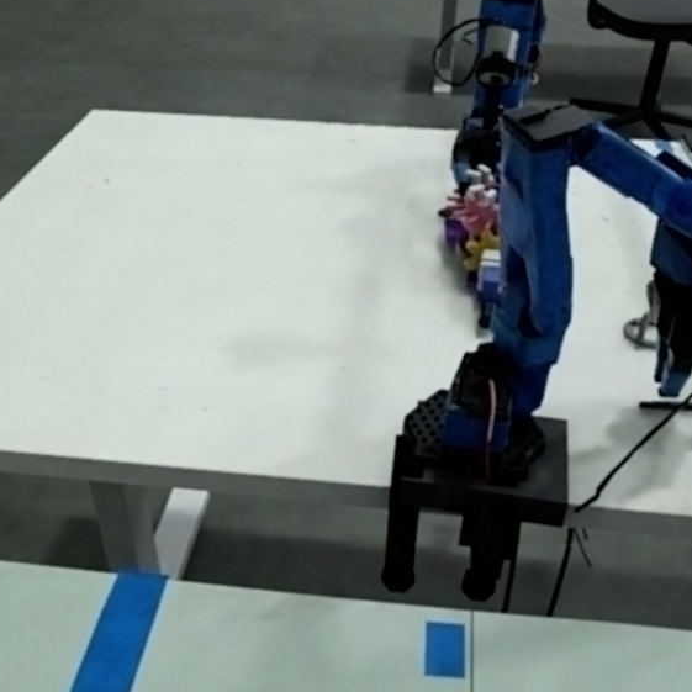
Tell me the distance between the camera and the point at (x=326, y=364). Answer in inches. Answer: 30.3
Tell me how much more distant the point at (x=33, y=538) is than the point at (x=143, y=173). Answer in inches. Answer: 17.3
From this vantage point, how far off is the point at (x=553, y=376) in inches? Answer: 29.9
